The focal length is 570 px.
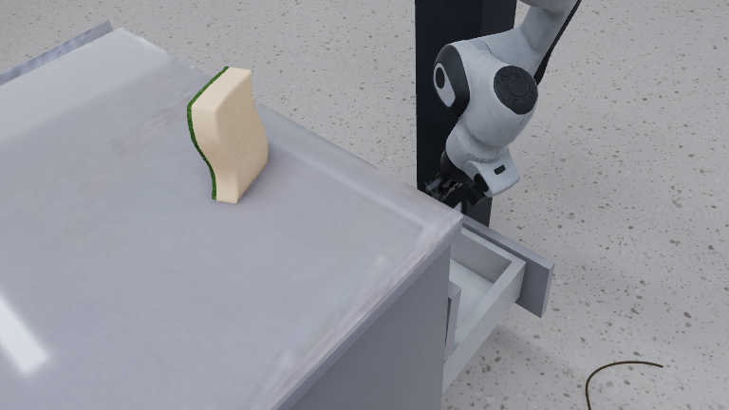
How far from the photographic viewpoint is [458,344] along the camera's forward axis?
86.1 cm

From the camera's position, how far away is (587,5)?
8.160 feet

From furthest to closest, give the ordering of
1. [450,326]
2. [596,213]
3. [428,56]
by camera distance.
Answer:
[596,213] → [428,56] → [450,326]

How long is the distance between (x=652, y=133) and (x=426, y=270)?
165.0 cm

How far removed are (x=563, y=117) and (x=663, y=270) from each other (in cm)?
67.6

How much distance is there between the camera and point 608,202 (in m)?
1.68

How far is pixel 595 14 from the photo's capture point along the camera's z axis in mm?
2427

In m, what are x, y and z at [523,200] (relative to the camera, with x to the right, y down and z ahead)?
(0.476, -0.013, 1.712)

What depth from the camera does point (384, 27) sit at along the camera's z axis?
2.48m

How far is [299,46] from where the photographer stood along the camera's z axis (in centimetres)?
242.2

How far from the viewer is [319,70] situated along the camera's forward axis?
7.494 ft

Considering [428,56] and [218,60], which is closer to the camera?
[428,56]

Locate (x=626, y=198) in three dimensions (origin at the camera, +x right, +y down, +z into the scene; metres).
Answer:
(0.775, -0.018, 1.687)

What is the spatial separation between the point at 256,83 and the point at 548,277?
1.62 metres

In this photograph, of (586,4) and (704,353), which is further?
(586,4)

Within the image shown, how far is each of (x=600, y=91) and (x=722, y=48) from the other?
1.866 feet

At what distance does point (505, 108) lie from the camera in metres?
0.78

